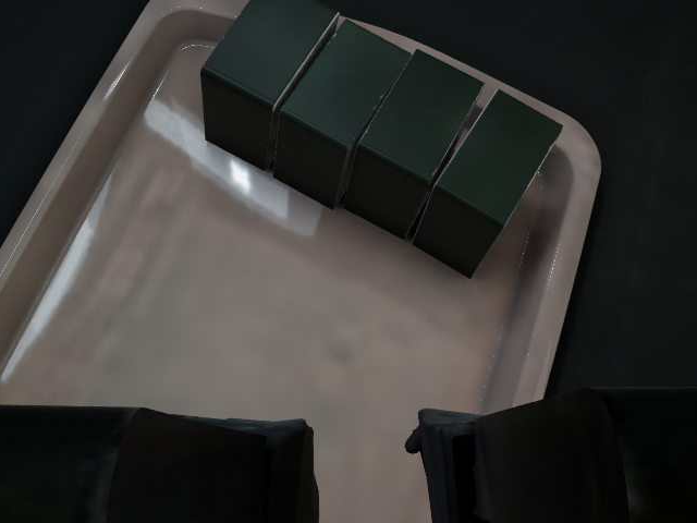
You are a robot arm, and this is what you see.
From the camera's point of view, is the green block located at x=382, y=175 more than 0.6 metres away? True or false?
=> False.
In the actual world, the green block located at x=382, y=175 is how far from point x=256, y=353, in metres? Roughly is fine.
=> 0.06 metres.
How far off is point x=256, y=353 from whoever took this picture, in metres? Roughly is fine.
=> 0.27 metres.
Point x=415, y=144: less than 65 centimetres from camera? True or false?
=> True.
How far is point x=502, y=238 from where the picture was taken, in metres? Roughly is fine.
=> 0.30 metres.
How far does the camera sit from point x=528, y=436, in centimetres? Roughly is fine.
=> 7 centimetres.
